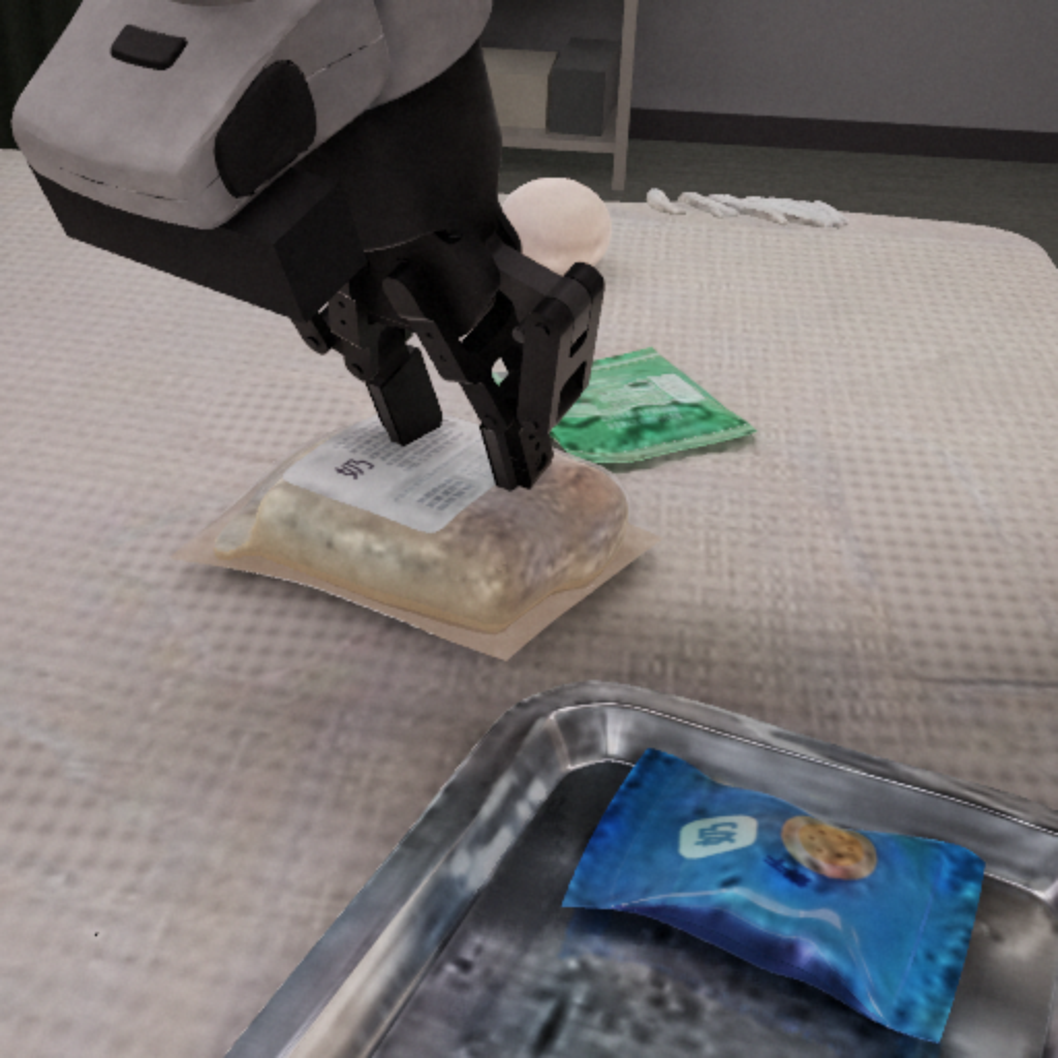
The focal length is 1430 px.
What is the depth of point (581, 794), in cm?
41.7
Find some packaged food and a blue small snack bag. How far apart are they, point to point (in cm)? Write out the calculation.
Packaged food: at (430, 503), depth ≈ 48.5 cm
Blue small snack bag: at (842, 895), depth ≈ 35.6 cm
Gap across the image ≈ 15.0 cm
Depth gap = 48.5 - 35.6 = 12.9 cm
Straight-line distance = sqrt(gap across the image^2 + depth gap^2) = sqrt(15.0^2 + 12.9^2) = 19.8 cm
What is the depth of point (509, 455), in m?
0.486
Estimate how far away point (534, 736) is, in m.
0.419
